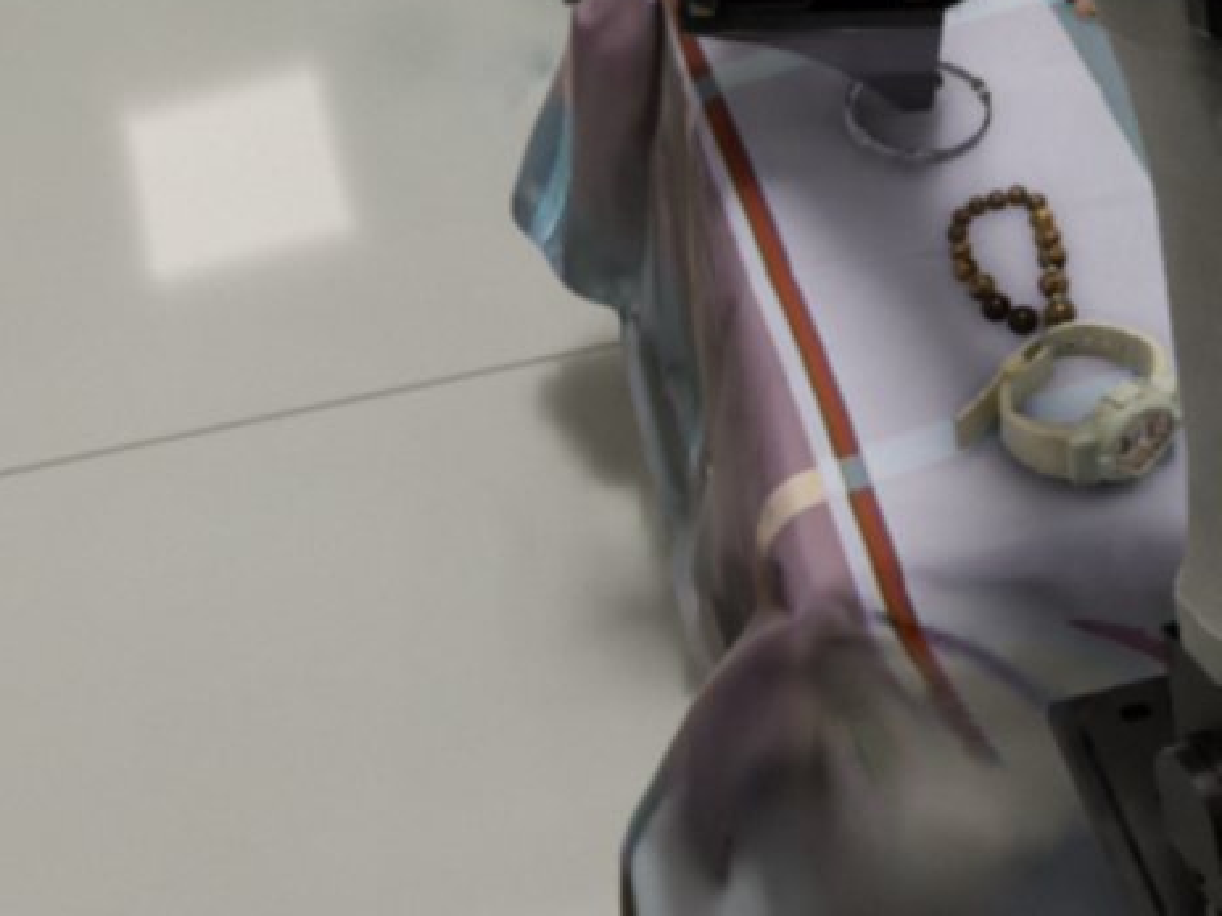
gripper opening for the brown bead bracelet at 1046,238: 4.2 cm
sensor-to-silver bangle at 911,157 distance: 82.3 cm
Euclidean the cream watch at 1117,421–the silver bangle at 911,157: 16.7 cm
